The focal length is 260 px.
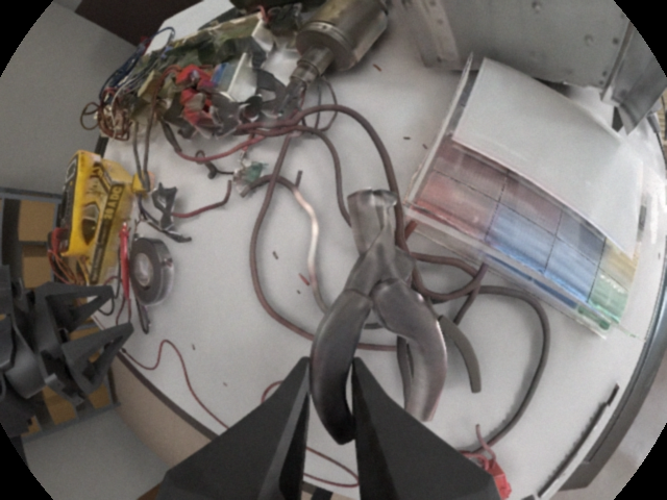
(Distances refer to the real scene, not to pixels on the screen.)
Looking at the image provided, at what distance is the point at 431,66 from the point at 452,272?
0.161m

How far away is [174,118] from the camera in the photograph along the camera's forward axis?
0.190 meters

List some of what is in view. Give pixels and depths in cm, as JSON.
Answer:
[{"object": "long dark cable", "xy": [305, 113], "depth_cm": 16.7}, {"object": "brassy metallic cylinder", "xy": [352, 21], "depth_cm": 13.9}, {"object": "dark grey pliers", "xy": [348, 319], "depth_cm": 9.4}]

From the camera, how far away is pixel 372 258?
0.329ft

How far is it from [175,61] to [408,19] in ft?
0.870

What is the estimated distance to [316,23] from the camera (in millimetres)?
140

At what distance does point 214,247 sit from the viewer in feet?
0.728

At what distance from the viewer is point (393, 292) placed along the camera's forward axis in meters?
0.096

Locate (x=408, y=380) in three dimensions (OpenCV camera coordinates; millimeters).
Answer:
(45, 79, 138)

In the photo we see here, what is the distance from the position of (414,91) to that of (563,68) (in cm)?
11.9

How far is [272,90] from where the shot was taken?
189 millimetres

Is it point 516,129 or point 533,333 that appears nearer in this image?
point 516,129

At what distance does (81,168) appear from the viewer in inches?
8.33

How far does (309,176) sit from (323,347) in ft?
0.457

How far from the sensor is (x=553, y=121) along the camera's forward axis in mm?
106

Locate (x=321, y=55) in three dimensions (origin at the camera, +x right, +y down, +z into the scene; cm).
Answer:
(-0.9, -14.8, 15.8)

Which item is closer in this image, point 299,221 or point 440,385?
point 440,385

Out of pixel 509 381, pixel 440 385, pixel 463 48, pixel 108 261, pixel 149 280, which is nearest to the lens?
pixel 440 385
